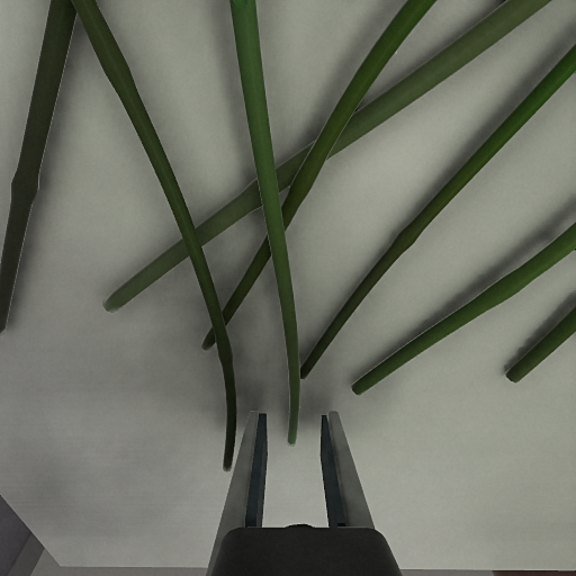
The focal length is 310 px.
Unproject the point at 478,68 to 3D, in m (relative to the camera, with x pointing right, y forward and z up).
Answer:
(0.042, 0.069, 0.049)

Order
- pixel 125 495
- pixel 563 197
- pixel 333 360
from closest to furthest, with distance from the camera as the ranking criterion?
pixel 563 197 → pixel 333 360 → pixel 125 495

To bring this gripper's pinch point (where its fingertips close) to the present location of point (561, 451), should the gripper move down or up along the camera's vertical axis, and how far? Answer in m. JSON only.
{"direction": "down", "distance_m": 0.021}

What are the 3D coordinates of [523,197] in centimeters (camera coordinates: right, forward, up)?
(6.4, 8.5, 2.5)

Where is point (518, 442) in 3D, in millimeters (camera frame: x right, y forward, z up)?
(110, 149, -74)

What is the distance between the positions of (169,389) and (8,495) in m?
0.14

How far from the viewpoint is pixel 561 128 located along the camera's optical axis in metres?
0.08

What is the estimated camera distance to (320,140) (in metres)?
0.07

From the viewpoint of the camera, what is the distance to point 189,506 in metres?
0.18

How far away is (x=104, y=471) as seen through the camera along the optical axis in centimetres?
16.1

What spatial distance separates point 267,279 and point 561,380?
12.6 cm

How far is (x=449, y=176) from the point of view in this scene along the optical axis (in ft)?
0.27

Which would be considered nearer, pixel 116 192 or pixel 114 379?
pixel 116 192

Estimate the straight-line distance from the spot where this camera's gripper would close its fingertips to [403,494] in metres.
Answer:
0.10

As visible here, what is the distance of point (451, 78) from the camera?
0.230 feet

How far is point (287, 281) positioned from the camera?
0.08m

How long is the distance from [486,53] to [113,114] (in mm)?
85

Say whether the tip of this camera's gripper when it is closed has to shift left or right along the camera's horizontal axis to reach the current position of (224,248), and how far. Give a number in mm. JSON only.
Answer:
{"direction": "left", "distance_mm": 21}

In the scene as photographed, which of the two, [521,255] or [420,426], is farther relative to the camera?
[420,426]

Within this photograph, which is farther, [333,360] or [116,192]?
[333,360]

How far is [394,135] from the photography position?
76mm

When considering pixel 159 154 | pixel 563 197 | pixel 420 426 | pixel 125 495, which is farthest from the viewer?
pixel 125 495

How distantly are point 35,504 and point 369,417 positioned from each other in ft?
0.65

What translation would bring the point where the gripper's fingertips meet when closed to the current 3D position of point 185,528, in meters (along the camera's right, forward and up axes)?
(-0.068, 0.071, -0.093)

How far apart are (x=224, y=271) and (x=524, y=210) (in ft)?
0.29

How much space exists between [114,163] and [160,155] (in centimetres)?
2.3

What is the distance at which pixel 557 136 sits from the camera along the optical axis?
7.7 cm
